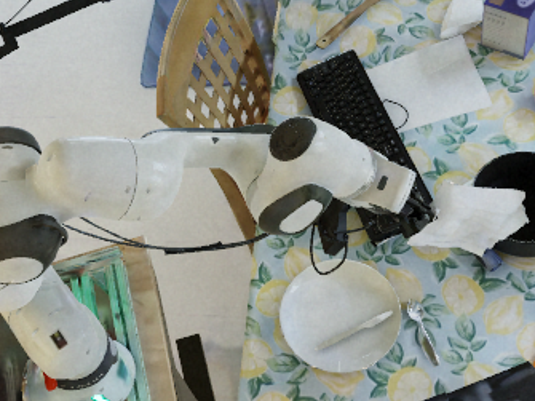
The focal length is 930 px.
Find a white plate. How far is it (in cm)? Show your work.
Position in the image: (320, 297)
Opposite edges: (279, 315), (400, 315)
Size in pixels = 400 - 279 = 121 px
Physical size ≈ 21.7 cm
Depth = focal length × physical size / size in pixels = 930 × 21.7 / 121 = 166.8 cm
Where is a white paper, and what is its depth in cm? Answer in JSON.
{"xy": [425, 71], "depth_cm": 196.2}
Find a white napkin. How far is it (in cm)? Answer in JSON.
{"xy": [503, 208], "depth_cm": 143.9}
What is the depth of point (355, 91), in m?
1.95
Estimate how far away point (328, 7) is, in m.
2.12
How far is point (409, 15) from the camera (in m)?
2.05
